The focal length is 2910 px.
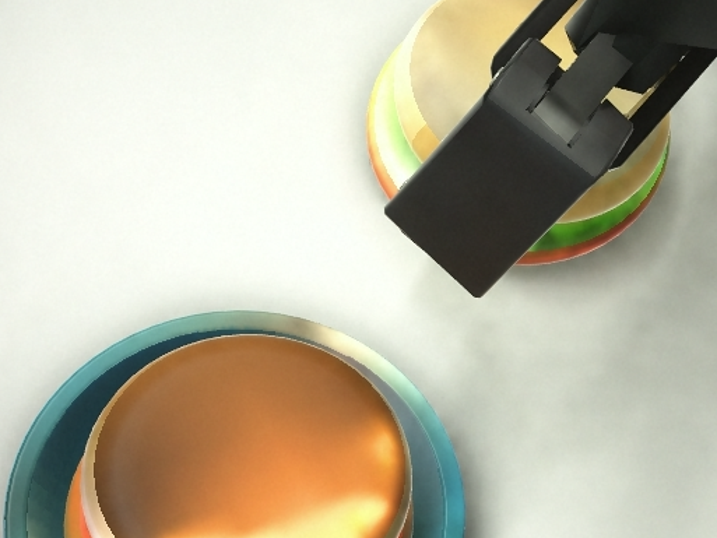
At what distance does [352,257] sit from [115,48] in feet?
0.252

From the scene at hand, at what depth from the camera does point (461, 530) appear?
0.624 meters

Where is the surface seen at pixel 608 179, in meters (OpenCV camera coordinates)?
(0.057, -0.020, 0.660)

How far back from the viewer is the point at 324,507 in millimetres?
595

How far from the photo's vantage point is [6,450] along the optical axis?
2.086ft

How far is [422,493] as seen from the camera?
632mm

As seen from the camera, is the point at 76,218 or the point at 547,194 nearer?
the point at 547,194

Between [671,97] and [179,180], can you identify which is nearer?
[671,97]

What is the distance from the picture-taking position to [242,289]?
2.174ft

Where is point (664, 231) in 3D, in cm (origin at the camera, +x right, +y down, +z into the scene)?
(7.2, -0.9, 68.7)

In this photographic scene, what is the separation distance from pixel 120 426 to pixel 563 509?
0.109 metres

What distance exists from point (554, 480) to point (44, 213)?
5.15 inches

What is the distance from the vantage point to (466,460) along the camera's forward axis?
651mm

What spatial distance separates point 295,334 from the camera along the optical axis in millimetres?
641

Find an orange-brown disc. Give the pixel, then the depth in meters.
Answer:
[199, 417], 0.602 meters

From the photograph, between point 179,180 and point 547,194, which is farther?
point 179,180

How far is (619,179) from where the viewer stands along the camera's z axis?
2.169 feet

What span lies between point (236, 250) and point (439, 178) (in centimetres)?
9.9
